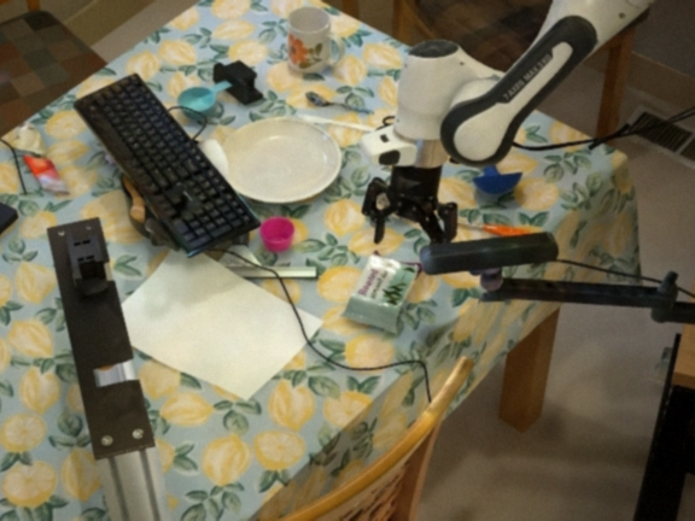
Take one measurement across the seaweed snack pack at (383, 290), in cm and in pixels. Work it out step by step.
Real size ≈ 8.2 cm
Opposite edges: (358, 280), (403, 299)
Size in pixels = √((403 − 358)² + (299 − 280)²) = 49 px
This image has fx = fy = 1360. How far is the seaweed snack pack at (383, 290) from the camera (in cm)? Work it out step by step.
Distance from the camera = focal length × real size ÷ size in pixels = 1360 × 8.2 ÷ 49 = 227.6 cm
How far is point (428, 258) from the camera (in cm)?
173.5
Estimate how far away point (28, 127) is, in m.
2.511
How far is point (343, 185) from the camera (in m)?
2.382
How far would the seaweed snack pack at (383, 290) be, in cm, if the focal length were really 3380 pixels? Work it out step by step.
Distance from the camera = focal length × real size ÷ size in pixels = 3380 × 8.2 ÷ 49 = 565.6 cm
